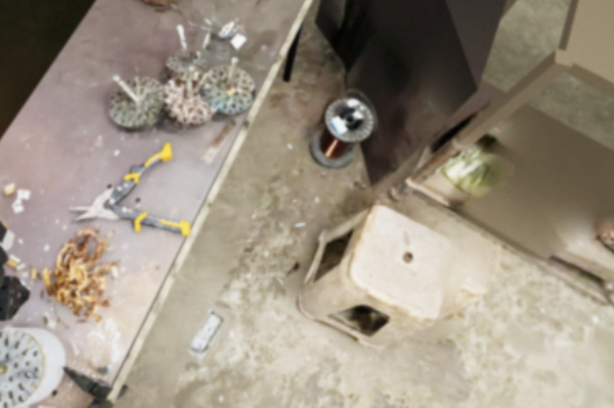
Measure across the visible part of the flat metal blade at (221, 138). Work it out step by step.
True size ~ 11.4 cm
Edge pixels: (204, 161), (235, 122)
Size in pixels = sqrt((235 - 204)**2 + (161 - 122)**2) = 50 px
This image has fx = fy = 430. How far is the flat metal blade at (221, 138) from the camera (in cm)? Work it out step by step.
Distance from the camera = focal length * true size / size in pixels = 430 * 11.4 / 50 = 98.0 cm
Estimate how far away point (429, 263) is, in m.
1.162
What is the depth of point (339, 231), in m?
1.396
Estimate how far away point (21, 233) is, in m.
0.871
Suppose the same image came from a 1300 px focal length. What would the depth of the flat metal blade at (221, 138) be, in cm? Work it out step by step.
Distance from the camera = focal length * true size / size in pixels = 1300 * 11.4 / 50 = 296.4 cm
